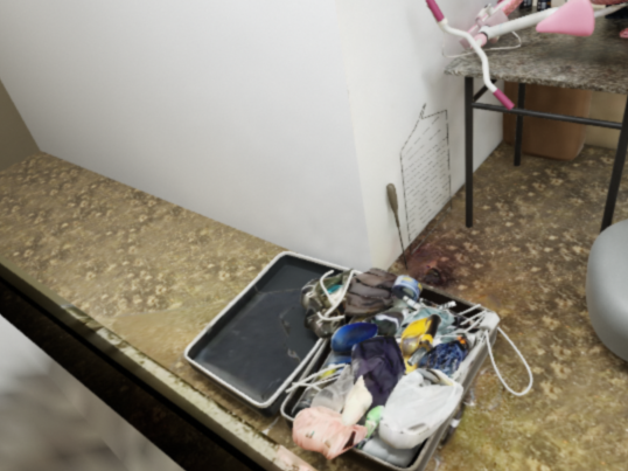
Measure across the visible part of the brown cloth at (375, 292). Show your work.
Real span ≈ 16.7 cm
Edge pixels: (346, 292), (392, 292)
Span in pixels = 392 − 346 = 46 px
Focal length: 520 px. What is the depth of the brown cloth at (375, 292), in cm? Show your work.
Depth = focal length × real span ÷ span in pixels = 520 × 16.7 ÷ 46 = 188.8 cm
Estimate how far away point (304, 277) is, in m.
2.23
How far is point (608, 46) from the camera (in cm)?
177.4
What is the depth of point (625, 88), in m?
1.54
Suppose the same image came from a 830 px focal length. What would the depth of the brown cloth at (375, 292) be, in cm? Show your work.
Depth = focal length × real span ÷ span in pixels = 830 × 16.7 ÷ 46 = 301.3 cm
